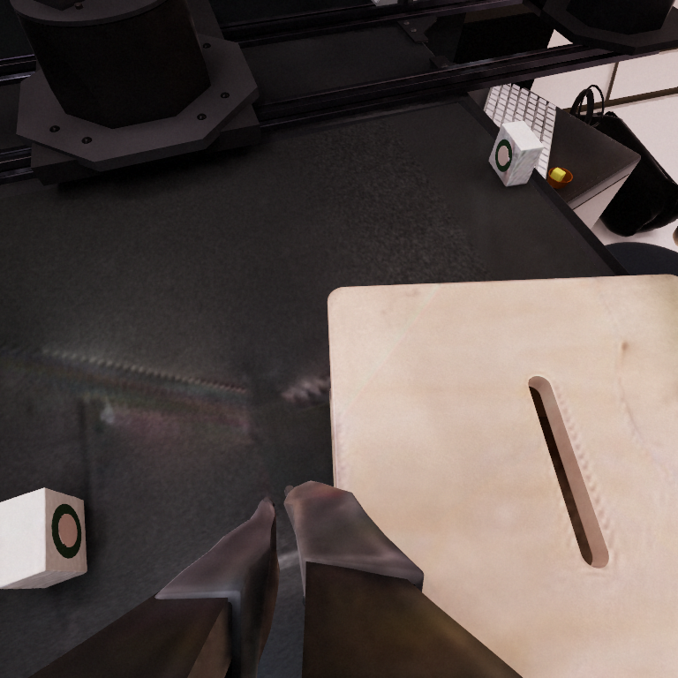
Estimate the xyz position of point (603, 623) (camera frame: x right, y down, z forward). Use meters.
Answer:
(0.071, 0.076, 0.111)

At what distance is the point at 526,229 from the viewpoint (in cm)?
33.7

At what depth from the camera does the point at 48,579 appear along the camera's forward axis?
194 millimetres

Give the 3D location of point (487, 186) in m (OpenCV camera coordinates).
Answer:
(0.131, -0.134, 0.363)

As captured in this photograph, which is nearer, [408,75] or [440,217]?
[440,217]

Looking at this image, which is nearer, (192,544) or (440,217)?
(192,544)

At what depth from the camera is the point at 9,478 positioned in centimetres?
23.4

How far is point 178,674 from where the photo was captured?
1.42 inches

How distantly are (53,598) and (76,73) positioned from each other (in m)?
0.348

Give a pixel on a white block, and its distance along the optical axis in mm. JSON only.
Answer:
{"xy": [522, 143], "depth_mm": 335}

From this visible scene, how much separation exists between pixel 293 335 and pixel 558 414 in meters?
0.179

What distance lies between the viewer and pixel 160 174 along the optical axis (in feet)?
1.209

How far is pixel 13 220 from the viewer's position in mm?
338

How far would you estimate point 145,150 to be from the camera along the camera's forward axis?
32.8 centimetres

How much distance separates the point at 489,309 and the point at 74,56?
34.5 cm

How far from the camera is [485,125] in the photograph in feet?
1.365

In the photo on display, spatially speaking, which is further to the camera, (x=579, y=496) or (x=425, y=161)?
(x=425, y=161)

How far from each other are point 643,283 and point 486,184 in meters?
0.226
